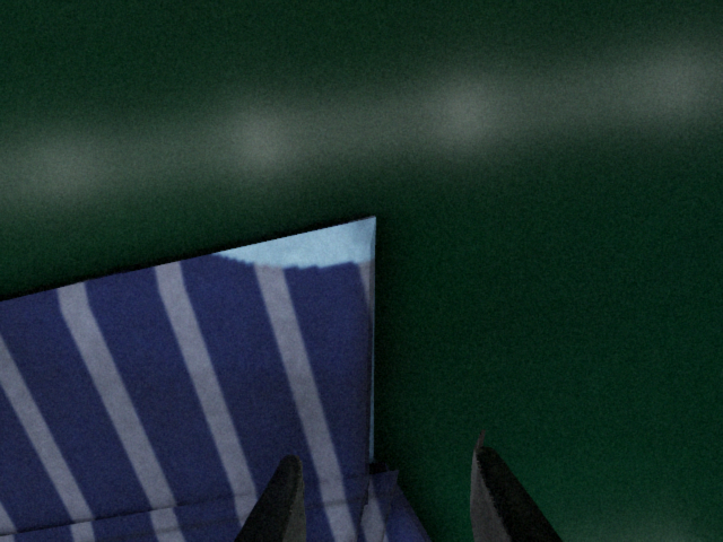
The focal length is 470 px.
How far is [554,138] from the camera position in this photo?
115mm

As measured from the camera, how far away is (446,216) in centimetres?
12.2

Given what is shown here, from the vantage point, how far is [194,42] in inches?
4.22

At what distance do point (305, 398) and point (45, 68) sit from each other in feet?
0.335

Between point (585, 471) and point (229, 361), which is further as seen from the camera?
point (585, 471)

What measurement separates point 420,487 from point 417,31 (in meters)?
0.135

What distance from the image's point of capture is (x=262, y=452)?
0.438 feet

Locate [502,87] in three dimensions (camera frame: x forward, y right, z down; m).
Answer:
(0.110, 0.033, -0.043)

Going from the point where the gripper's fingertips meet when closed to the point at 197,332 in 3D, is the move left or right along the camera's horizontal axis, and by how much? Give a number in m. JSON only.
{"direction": "left", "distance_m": 0.049}

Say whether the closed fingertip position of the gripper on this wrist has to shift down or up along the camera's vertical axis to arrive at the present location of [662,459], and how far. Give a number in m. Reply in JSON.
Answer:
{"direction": "down", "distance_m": 0.018}

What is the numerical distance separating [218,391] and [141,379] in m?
0.021

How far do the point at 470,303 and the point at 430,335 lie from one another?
0.015 m

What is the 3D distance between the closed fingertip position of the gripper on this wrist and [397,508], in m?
0.057

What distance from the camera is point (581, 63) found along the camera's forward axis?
108 mm

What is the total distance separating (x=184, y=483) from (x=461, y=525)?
0.093 meters

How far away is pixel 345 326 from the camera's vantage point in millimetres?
122

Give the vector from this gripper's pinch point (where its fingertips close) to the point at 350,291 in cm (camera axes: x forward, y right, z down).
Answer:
(1.9, -0.8, -3.7)

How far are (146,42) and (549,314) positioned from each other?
123mm

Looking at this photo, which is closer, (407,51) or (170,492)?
(407,51)

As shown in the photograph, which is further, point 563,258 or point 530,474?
point 530,474

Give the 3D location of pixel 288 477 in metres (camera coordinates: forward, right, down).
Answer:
(0.089, -0.014, 0.039)

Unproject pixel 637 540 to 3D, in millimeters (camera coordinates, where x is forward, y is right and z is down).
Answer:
(164, 96, 94)

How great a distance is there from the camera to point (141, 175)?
0.118 m

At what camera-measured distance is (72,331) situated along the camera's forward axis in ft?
0.407

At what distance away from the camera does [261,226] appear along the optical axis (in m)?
0.123
